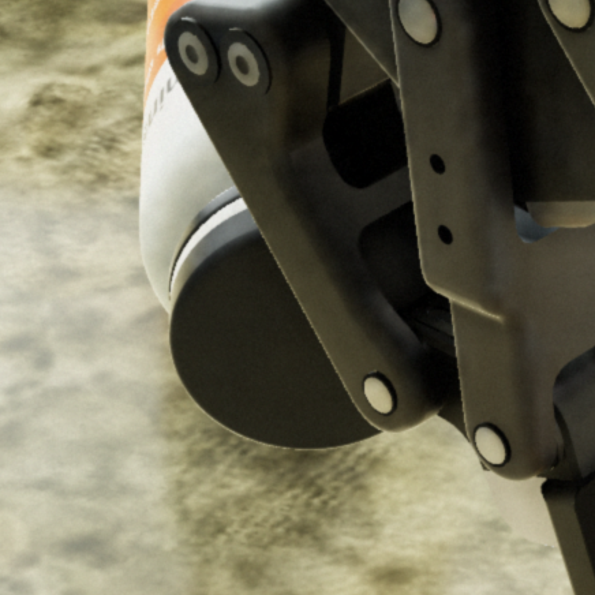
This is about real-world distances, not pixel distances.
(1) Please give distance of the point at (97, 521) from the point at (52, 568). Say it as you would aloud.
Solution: One centimetre.
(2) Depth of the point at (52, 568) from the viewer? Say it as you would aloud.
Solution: Forty centimetres.
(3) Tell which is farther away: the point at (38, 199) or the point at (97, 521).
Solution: The point at (38, 199).
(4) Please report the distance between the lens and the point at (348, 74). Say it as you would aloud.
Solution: Thirty-five centimetres.
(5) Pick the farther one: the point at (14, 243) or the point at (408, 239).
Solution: The point at (14, 243).
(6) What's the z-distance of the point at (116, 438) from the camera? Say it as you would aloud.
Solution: Forty-three centimetres.
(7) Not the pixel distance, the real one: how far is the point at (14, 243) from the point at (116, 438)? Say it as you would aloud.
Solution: Six centimetres.
